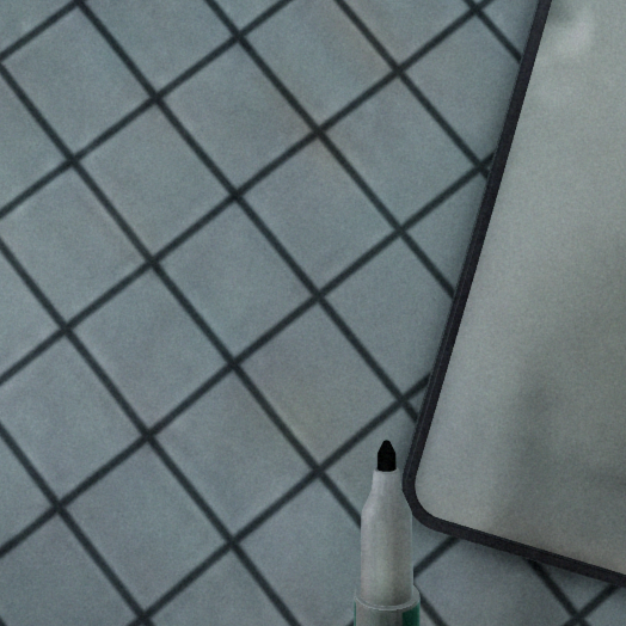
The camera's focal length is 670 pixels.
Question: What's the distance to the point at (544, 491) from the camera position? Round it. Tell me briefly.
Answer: The z-distance from the camera to the point at (544, 491) is 24 centimetres.

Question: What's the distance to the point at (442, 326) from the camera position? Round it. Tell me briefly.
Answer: The z-distance from the camera to the point at (442, 326) is 24 centimetres.

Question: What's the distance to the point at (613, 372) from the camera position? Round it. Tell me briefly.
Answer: The z-distance from the camera to the point at (613, 372) is 23 centimetres.

